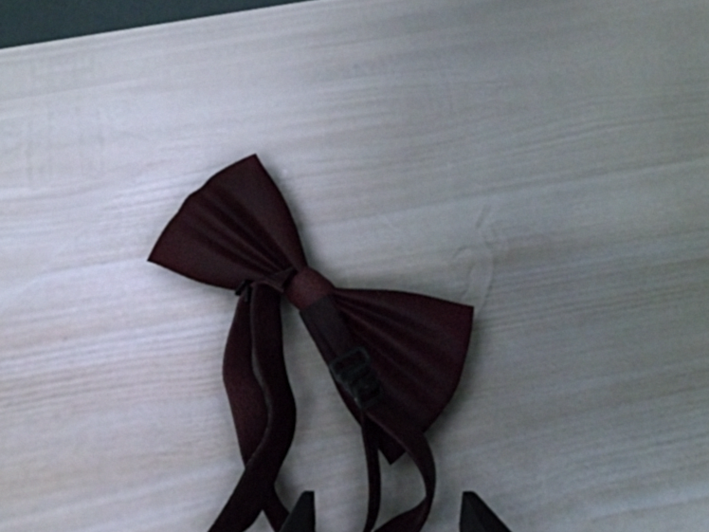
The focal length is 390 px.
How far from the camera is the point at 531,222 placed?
0.516 feet

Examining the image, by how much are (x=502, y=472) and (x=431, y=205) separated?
0.336 ft

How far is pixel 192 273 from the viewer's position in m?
0.14

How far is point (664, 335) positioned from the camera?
14.9 cm

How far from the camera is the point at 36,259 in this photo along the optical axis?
0.508ft

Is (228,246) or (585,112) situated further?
(585,112)

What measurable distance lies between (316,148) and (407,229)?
2.03 inches

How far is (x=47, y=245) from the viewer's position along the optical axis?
6.14 inches

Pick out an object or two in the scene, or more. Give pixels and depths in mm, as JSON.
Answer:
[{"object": "dark red bow tie", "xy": [415, 356], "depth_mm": 130}]

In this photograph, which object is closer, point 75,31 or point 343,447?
point 343,447

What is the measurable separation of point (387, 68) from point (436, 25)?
0.104 ft

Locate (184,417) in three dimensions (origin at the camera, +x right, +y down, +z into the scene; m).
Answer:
(-0.063, 0.056, 0.143)

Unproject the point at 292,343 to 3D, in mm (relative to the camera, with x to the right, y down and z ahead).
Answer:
(-24, 30, 148)

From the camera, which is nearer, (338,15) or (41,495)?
(41,495)

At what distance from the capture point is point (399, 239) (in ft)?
0.51

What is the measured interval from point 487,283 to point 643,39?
0.440ft

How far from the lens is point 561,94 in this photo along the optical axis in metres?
0.17

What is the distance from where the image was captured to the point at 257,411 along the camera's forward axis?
13.3 cm
